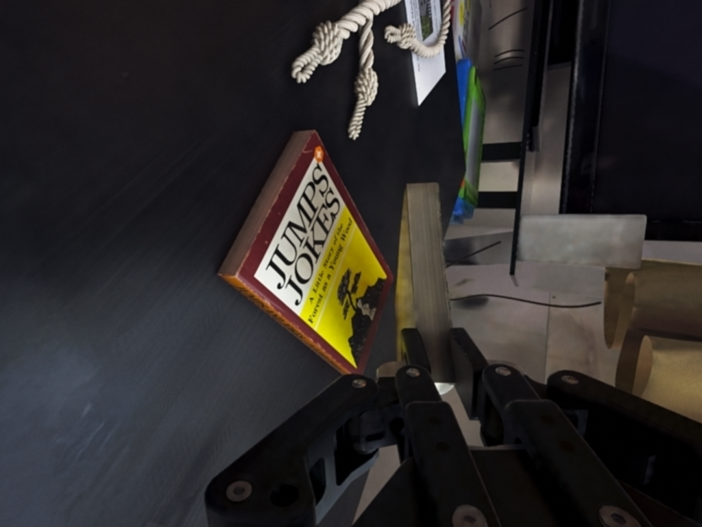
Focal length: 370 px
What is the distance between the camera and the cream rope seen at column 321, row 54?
about 232 millimetres
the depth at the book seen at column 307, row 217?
about 228 millimetres
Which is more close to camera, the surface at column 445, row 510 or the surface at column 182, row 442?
the surface at column 445, row 510
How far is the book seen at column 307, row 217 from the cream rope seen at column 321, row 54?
about 104 millimetres
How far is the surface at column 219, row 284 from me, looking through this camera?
about 189 millimetres
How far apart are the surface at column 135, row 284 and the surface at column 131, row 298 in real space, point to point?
about 6 millimetres
